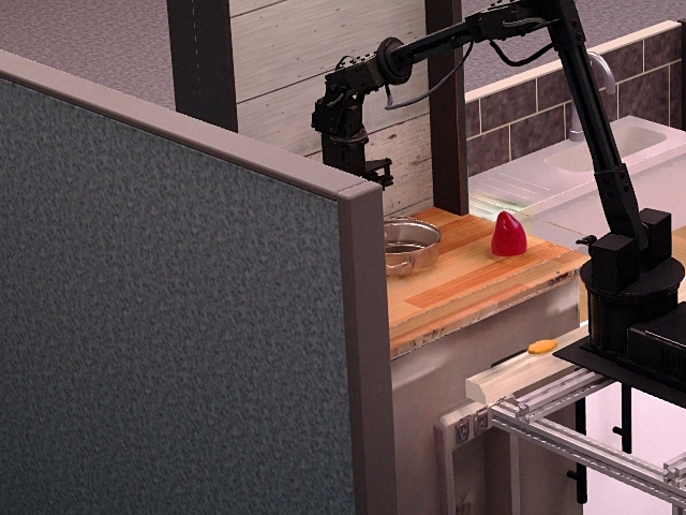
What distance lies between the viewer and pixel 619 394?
2923 millimetres

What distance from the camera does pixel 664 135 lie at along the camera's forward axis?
121.47 inches

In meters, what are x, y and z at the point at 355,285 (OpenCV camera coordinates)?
(0.011, 0.026, 2.273)

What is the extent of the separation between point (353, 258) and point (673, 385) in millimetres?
372

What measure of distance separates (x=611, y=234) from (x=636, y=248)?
0.093 ft

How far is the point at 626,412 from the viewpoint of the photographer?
9.526 feet

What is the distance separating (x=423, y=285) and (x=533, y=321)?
13.2 cm

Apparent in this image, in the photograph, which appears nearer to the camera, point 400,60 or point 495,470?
point 400,60

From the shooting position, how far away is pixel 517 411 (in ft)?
7.950

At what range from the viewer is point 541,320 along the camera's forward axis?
2730mm

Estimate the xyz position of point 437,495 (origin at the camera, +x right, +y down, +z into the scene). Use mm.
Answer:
(104, 260, 2690)

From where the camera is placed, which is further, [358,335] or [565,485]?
[565,485]

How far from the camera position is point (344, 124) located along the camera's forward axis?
2623 mm

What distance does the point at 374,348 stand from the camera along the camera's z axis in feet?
7.585

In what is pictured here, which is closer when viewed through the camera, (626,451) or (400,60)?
(400,60)

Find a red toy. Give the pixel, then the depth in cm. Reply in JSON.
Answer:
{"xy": [506, 240], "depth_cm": 274.7}

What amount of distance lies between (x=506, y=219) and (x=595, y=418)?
0.303m

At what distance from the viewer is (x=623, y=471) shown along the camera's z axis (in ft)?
7.668
